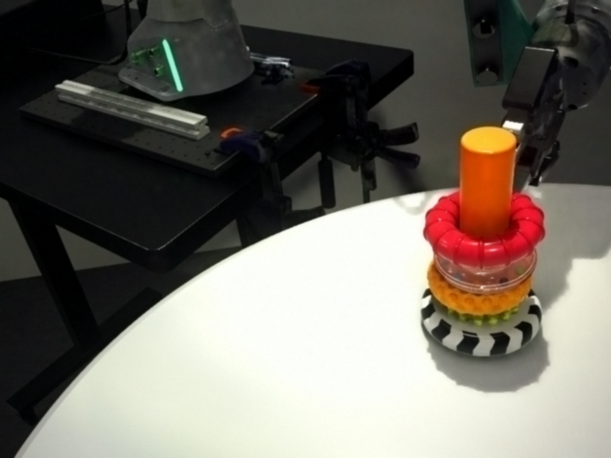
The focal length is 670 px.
The stacking toy post near 488,165 sits 505 mm from the camera.
The actual distance between the spot at 340,189 and the spot at 433,151 is close to 352 mm.
The distance from the stacking toy post near 488,165 to the spot at 95,422 is 396 mm.
As the crow flies, the spot at 399,299 to the spot at 462,105 is 1738 mm.
Between the spot at 337,112 and the spot at 340,189, the greater distance from the camera belongs to the spot at 340,189.
